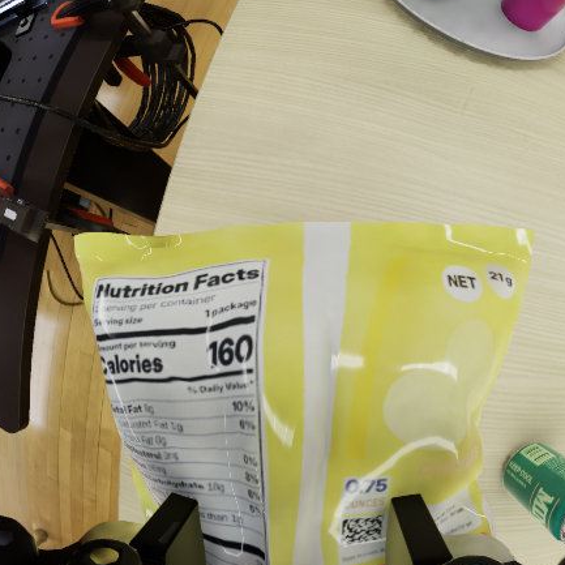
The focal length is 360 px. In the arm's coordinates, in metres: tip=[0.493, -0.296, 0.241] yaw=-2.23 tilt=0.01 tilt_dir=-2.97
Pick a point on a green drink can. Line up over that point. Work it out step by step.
Green drink can: at (548, 500)
Where the gripper would land: (310, 364)
Error right in the image ≈ 0.176 m
Error up in the image ≈ -0.104 m
Image right, in the arm's axes = (cos(yaw), sin(yaw)) = (cos(-2.23), sin(-2.23)) = (-0.612, -0.790)
Image up, in the arm's axes = (-sin(yaw), cos(yaw)) = (0.790, -0.612)
Move = error right × image right + error up × image up = 0.176 × (-0.612, -0.790) + (-0.104) × (0.790, -0.612) = (-0.190, -0.075) m
New position = tip + move = (0.493, -0.296) + (-0.190, -0.075) = (0.303, -0.371) m
Length of the move = √((-0.190)² + (-0.075)²) = 0.204 m
Lined up already (within 0.02 m)? 0.204 ≥ 0.02, so no
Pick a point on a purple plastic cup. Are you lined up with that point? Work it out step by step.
Purple plastic cup: at (525, 4)
Where the gripper would land: (310, 364)
Error right in the image ≈ 0.221 m
Error up in the image ≈ 0.343 m
Image right, in the arm's axes = (cos(yaw), sin(yaw)) = (cos(-2.23), sin(-2.23)) = (-0.612, -0.790)
Image up, in the arm's axes = (-sin(yaw), cos(yaw)) = (0.790, -0.612)
Move = error right × image right + error up × image up = 0.221 × (-0.612, -0.790) + 0.343 × (0.790, -0.612) = (0.136, -0.385) m
New position = tip + move = (0.493, -0.296) + (0.136, -0.385) = (0.629, -0.681) m
Length of the move = √(0.136² + (-0.385)²) = 0.408 m
Lined up (within 0.02 m)? 0.408 ≥ 0.02, so no
